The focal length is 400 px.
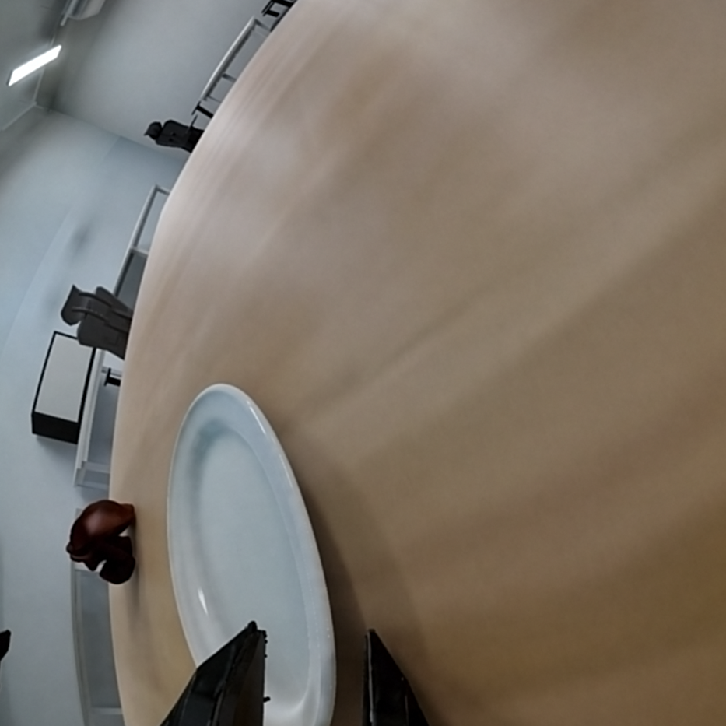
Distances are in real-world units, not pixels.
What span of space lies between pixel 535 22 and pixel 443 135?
6.4cm

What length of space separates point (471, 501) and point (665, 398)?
48mm

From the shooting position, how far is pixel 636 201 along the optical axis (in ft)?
0.23

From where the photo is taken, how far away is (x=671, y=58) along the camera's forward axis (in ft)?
0.20

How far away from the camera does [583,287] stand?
0.252ft

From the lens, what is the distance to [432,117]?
0.13 m

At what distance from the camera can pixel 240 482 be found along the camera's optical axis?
0.16m

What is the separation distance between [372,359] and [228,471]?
0.10m

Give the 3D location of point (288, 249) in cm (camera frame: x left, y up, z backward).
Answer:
(3.8, 5.8, -19.6)

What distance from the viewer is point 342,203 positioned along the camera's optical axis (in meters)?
0.17

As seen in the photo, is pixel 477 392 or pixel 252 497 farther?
pixel 252 497

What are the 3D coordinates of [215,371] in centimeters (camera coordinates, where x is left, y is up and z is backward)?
(9.1, -0.5, -23.3)

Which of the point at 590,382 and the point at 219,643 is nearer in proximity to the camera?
the point at 590,382

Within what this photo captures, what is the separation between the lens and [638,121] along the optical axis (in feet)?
0.23

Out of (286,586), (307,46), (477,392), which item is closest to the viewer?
(477,392)

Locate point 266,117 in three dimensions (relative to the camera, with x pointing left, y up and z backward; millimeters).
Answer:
(97, 249, -340)

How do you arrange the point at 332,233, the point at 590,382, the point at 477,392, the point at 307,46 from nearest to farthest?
the point at 590,382
the point at 477,392
the point at 332,233
the point at 307,46

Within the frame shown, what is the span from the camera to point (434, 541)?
0.09m

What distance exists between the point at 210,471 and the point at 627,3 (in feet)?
0.88

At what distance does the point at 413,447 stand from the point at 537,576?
4.7 cm

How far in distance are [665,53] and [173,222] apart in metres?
0.74

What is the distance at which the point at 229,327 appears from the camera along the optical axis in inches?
9.16

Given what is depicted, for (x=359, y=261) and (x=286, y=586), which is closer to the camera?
(x=286, y=586)
